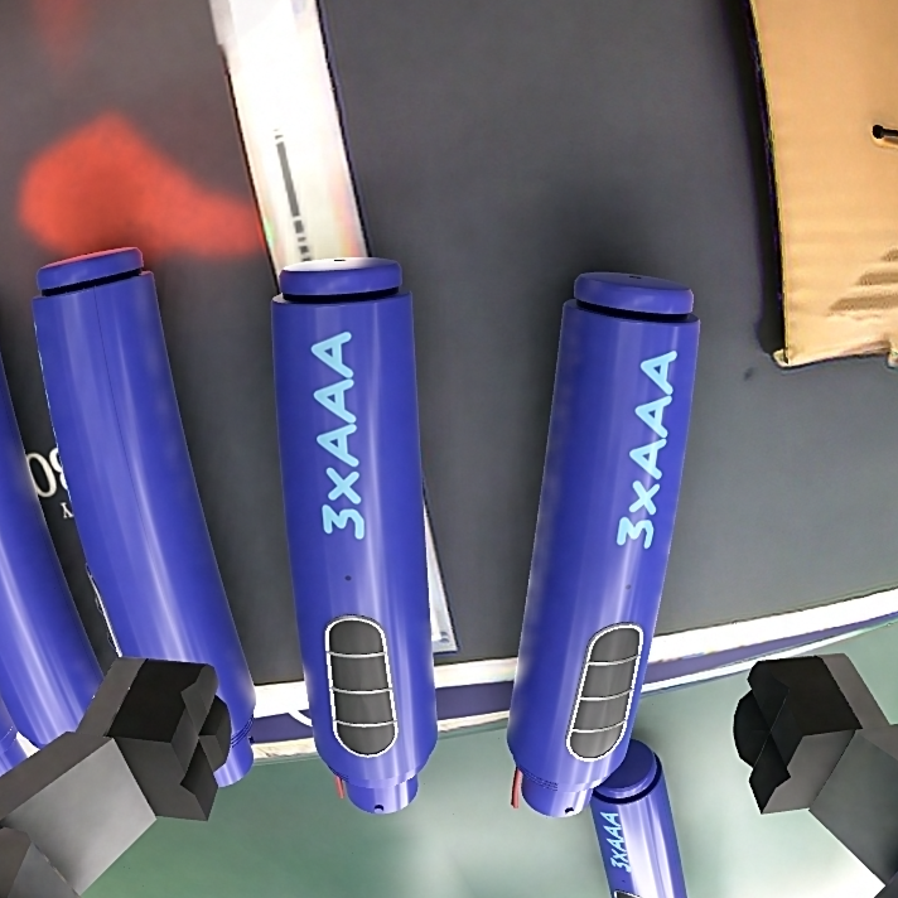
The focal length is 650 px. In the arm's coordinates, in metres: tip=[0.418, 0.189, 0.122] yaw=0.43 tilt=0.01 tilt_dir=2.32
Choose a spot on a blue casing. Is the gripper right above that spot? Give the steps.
Blue casing: at (341, 517)
Going straight down, the gripper lands at: (474, 435)
Gap right in the image ≈ -0.031 m
Gap up in the image ≈ -0.005 m
Image right, in the arm's axes = (cos(yaw), sin(yaw)) = (cos(0.43), sin(0.43)) = (0.909, 0.417)
Image up, in the arm's axes = (-sin(yaw), cos(yaw)) = (-0.417, 0.909)
Move = gap right × image right + gap up × image up = -0.031 × (0.909, 0.417) + (-0.005) × (-0.417, 0.909) = (-0.026, -0.017) m
New position = tip + move = (0.418, 0.189) + (-0.026, -0.017) = (0.392, 0.172) m
Length of the move = √((-0.026)² + (-0.017)²) = 0.031 m
Lined up (within 0.02 m)? 0.031 ≥ 0.02, so no
